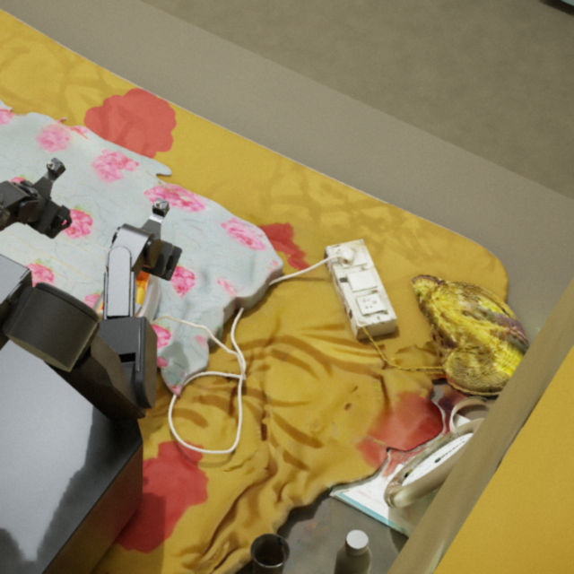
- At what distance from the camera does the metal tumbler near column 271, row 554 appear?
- Roughly 12.8 ft
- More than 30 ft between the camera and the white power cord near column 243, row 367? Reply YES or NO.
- NO
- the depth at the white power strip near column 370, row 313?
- Roughly 13.9 ft
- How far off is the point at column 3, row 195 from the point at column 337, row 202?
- Roughly 2.8 ft
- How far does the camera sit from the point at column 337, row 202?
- Roughly 14.7 ft
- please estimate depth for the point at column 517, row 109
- Roughly 15.4 ft
